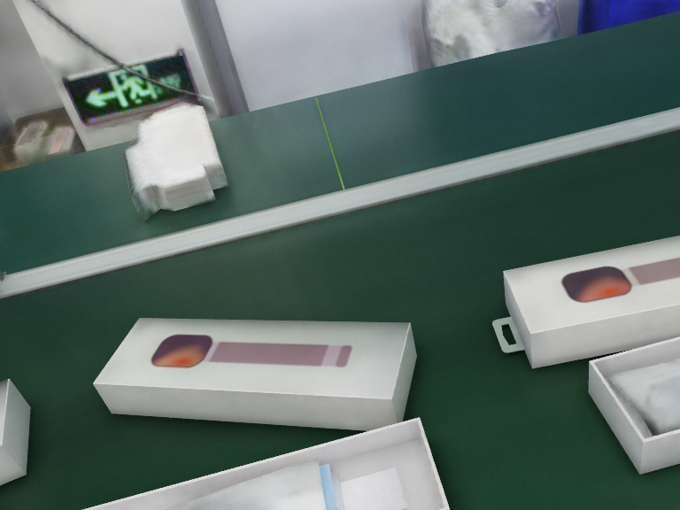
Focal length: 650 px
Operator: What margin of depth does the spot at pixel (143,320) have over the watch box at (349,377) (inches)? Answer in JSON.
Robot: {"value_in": 4.1}
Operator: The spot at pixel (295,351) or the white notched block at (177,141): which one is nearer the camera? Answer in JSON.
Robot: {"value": "spot at pixel (295,351)"}
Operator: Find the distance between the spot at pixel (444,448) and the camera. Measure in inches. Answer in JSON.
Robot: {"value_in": 17.1}
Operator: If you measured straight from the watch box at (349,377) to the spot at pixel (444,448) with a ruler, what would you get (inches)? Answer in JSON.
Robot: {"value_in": 3.1}
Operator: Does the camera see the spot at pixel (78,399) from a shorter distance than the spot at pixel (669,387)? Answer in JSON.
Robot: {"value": false}
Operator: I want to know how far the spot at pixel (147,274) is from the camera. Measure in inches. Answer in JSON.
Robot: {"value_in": 26.9}
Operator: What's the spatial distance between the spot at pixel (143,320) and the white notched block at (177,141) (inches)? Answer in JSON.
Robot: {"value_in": 14.2}
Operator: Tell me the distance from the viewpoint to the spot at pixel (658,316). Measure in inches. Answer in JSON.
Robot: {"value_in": 17.6}
